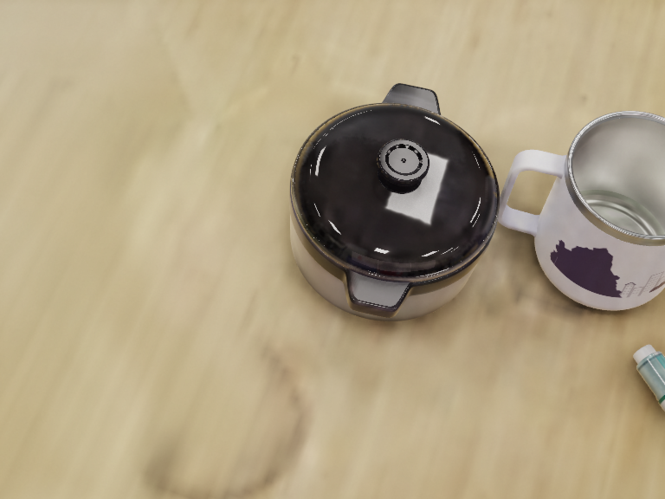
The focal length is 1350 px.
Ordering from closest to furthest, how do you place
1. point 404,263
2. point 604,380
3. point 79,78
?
point 404,263, point 604,380, point 79,78

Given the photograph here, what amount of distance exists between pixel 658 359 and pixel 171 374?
0.289 metres

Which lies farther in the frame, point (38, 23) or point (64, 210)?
point (38, 23)

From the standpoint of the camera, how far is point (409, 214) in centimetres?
77.1

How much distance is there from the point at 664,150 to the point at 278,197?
0.240m

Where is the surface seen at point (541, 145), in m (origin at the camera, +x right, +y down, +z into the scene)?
(0.139, -0.069, 0.897)

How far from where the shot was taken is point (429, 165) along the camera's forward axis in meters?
0.790

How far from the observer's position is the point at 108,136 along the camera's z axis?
865 millimetres

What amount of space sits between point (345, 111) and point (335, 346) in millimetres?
142

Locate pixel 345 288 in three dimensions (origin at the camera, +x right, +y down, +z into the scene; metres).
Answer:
(0.007, 0.023, 0.775)

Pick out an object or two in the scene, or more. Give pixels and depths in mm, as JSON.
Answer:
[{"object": "grey pot", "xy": [416, 301], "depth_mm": 793}, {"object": "black pot lid", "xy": [424, 215], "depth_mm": 772}, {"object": "white drink container", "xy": [611, 188], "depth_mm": 864}]

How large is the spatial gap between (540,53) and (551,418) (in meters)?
0.276

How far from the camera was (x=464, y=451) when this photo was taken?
2.560 feet

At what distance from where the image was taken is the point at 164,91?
88.8cm

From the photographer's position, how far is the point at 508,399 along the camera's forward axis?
31.50 inches

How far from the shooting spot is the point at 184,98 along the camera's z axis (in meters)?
0.887

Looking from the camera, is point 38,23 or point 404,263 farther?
point 38,23

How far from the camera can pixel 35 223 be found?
2.714ft
